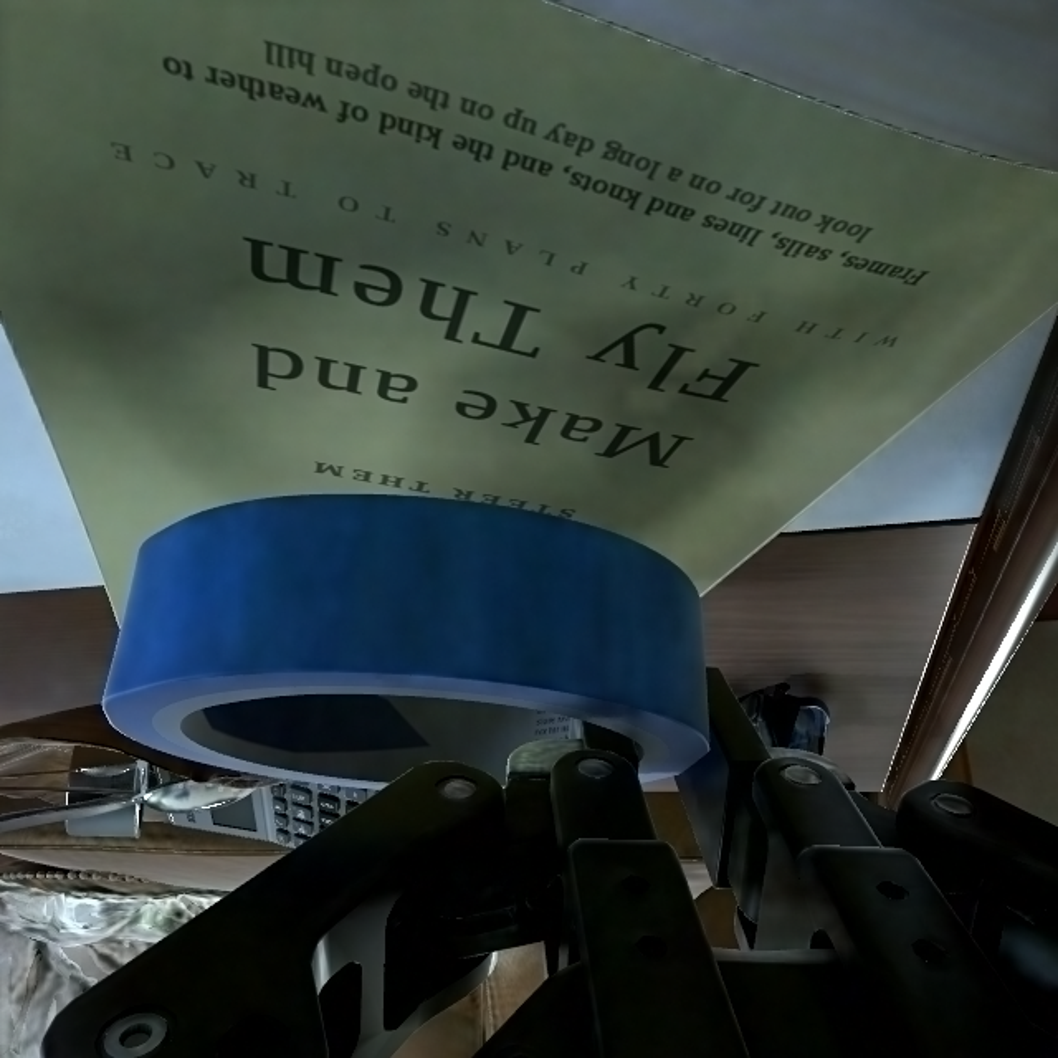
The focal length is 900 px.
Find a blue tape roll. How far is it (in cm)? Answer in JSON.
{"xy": [419, 637], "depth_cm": 10.9}
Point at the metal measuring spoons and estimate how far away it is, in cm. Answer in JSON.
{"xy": [164, 797], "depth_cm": 40.7}
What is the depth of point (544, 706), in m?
0.12
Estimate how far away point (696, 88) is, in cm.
8.5
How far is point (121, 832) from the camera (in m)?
0.43
